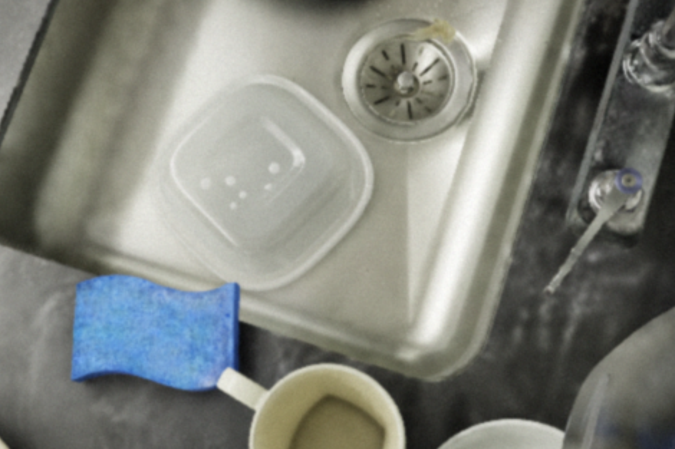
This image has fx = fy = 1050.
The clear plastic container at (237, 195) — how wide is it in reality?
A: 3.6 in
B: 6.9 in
B

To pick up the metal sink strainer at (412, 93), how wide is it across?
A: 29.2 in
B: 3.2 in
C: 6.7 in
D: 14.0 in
B

